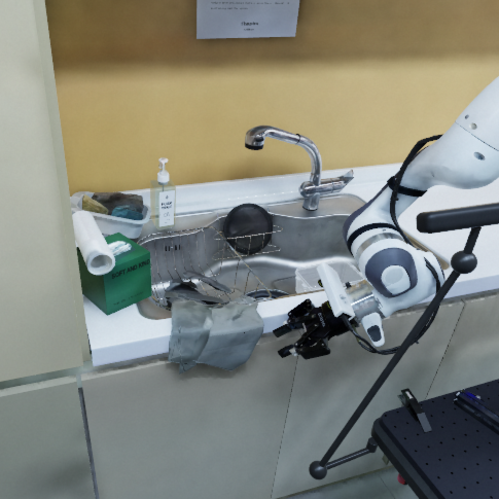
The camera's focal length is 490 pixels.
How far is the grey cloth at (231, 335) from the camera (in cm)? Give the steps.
Real span ≈ 18.2 cm
Edges: (220, 368), (246, 295)
Span in pixels = √((246 - 220)² + (368 - 295)²) = 77 px
Depth = focal length × real span / span in pixels = 490 × 18.2 / 77 = 115.8 cm
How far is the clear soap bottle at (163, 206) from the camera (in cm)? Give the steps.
Real span ≈ 14.2 cm
Edges: (163, 182), (163, 229)
Span in pixels = 229 - 182 = 47 px
Depth = focal length × real span / span in pixels = 490 × 14.2 / 47 = 148.0 cm
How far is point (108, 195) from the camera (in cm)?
141.4
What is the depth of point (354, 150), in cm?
168.4
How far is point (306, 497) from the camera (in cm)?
166.2
